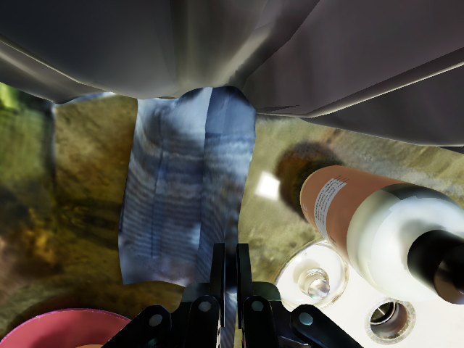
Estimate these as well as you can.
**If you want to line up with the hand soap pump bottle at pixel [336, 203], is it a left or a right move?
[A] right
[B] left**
A

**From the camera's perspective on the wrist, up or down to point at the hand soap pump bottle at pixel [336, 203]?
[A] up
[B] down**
A

